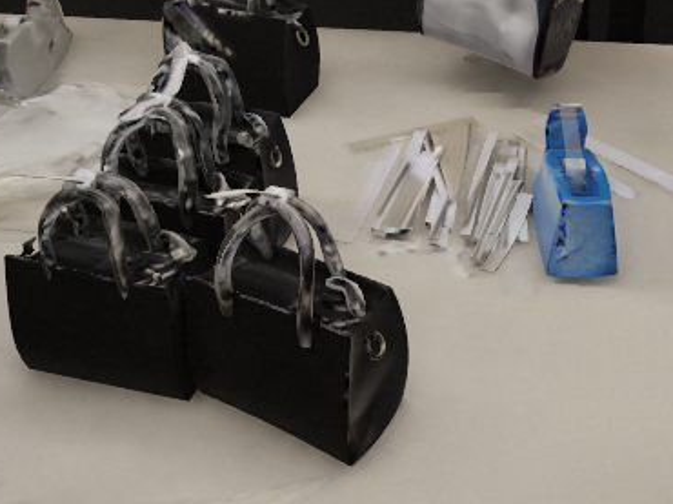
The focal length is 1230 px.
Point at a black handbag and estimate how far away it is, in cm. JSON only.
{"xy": [321, 383], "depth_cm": 109.6}
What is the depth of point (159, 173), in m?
1.331
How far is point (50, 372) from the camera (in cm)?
126.0
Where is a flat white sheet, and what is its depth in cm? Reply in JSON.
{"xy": [48, 126], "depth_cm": 166.7}
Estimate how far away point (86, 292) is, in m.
1.174
